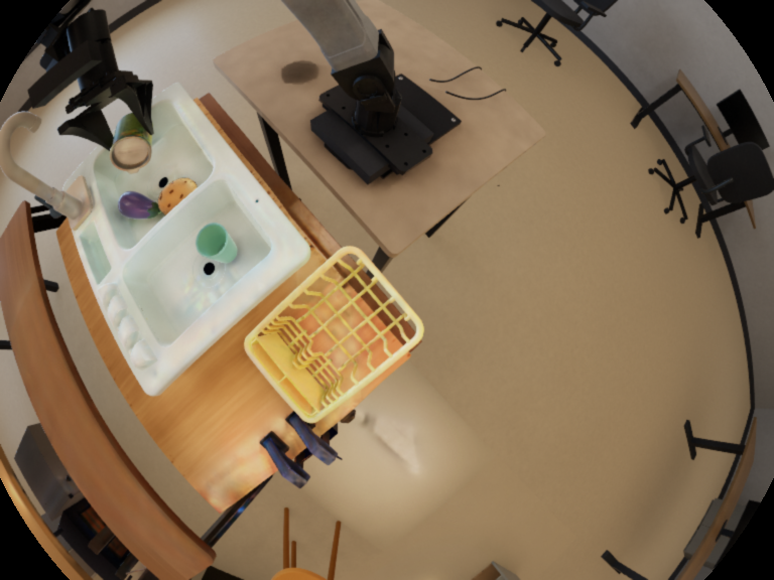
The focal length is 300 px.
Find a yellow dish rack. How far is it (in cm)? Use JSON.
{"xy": [261, 348], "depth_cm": 33.1}
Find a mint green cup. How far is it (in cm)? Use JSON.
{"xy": [214, 242], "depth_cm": 31.8}
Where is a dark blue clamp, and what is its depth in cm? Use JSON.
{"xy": [295, 477], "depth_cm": 29.9}
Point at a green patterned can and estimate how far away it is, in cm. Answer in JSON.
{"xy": [122, 127], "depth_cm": 23.9}
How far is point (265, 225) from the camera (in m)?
0.298
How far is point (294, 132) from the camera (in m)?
0.427
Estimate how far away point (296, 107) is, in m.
0.435
